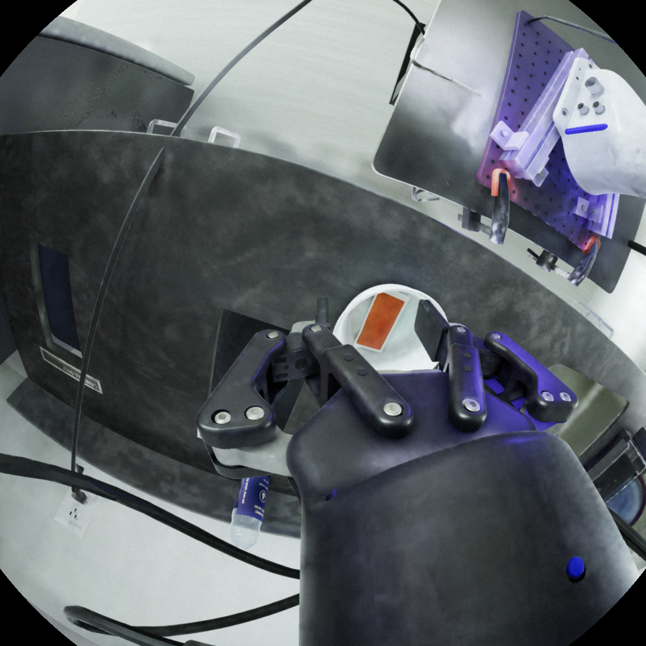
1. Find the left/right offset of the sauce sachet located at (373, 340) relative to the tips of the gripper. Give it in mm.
About 28 mm to the right.
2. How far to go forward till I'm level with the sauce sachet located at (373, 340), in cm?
The sauce sachet located at (373, 340) is 11.1 cm ahead.
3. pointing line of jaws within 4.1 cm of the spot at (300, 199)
no
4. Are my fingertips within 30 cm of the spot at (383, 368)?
yes
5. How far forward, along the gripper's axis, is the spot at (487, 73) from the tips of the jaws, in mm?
220 mm or so.
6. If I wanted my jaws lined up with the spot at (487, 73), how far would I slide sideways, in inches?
About 8.2 in to the right, I think.
